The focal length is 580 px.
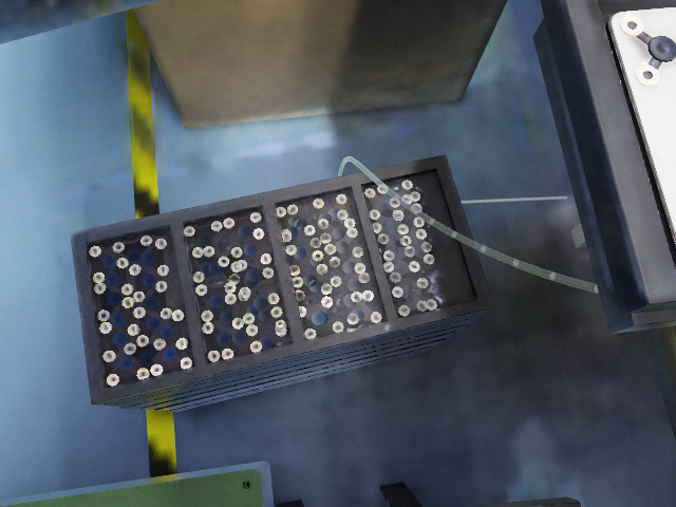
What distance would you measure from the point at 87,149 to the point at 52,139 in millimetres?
76

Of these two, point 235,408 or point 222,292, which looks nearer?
point 222,292

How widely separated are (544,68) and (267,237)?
16.41 inches

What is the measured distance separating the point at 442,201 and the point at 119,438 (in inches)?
28.60

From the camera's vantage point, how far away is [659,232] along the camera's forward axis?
0.310 m

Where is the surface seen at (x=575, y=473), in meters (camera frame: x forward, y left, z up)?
(1.066, -0.434, -0.403)

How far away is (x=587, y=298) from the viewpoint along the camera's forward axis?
3.810 ft

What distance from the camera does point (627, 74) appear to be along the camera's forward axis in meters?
0.337

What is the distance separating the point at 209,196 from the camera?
1.188 meters

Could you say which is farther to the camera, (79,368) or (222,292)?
(79,368)

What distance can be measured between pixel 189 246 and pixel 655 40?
0.541 metres

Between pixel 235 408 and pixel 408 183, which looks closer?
pixel 408 183

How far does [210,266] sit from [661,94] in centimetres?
52.0

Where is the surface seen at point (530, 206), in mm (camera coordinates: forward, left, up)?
(1212, -401, 98)

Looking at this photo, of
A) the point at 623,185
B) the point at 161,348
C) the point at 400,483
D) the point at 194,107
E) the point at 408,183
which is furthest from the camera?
the point at 194,107

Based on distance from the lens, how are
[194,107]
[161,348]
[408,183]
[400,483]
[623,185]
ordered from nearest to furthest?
[623,185] → [161,348] → [408,183] → [400,483] → [194,107]

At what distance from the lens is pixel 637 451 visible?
1.082 metres

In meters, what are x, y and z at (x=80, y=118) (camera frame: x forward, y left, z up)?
(1.225, 0.541, 0.283)

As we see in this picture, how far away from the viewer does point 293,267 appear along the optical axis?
715 millimetres

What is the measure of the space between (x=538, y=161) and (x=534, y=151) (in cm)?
2.3

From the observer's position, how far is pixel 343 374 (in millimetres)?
1099

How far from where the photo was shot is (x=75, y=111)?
1.230m

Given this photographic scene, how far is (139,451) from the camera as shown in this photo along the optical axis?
1045mm
